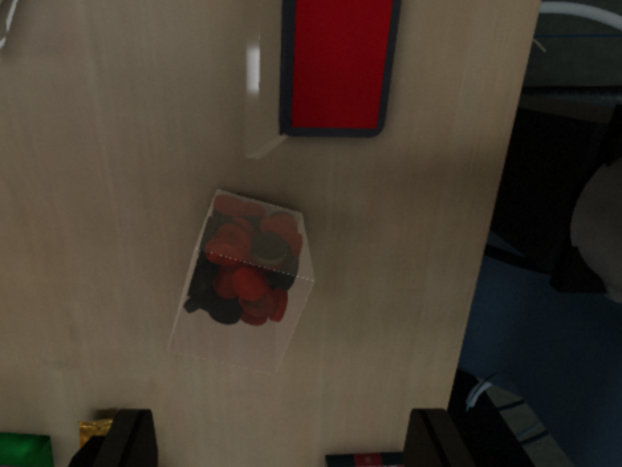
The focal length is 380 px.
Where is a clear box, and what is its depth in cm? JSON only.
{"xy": [231, 281], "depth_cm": 24.0}
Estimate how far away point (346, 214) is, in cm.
34.0
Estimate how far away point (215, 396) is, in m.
0.423
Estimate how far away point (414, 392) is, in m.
0.425
